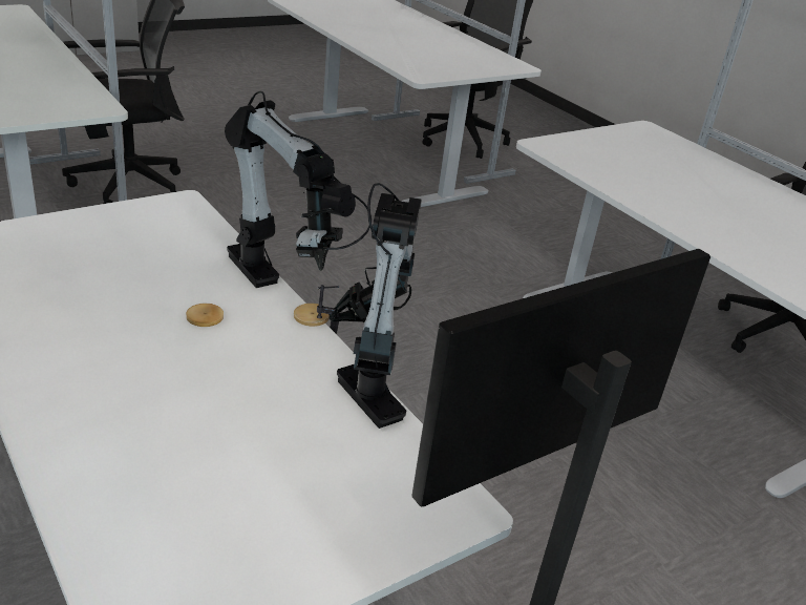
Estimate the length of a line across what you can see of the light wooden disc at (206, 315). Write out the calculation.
True size ≈ 9.1 cm
Edges: (186, 315), (223, 315)
Size in pixels = 223 − 186 = 37 px
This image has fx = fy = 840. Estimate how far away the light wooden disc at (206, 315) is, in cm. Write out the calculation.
Depth = focal length × true size ÷ size in pixels = 840 × 9.1 ÷ 37 = 206.6 cm
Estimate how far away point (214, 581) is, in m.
1.428
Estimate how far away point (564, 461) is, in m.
2.848
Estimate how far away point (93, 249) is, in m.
2.295
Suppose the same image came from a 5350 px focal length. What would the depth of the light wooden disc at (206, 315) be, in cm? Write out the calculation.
Depth = focal length × true size ÷ size in pixels = 5350 × 9.1 ÷ 37 = 1315.8 cm
